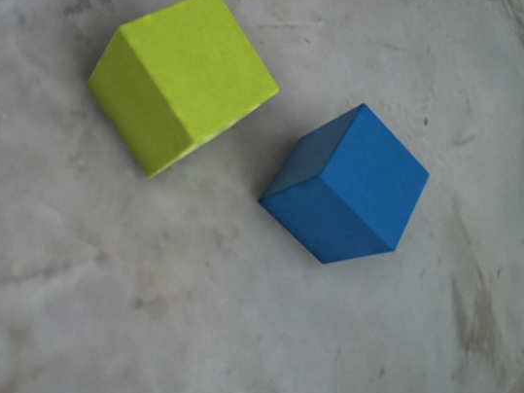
Prompt: How far is the blue cube @ x=358, y=184 located from the lime green cube @ x=152, y=79?
Response: Around 0.058 metres.

Prompt: Which is more close to camera, the blue cube @ x=358, y=184 or the lime green cube @ x=152, y=79?
Response: The lime green cube.

Prompt: Width across the lime green cube @ x=152, y=79, please.
Response: Around 0.040 metres.

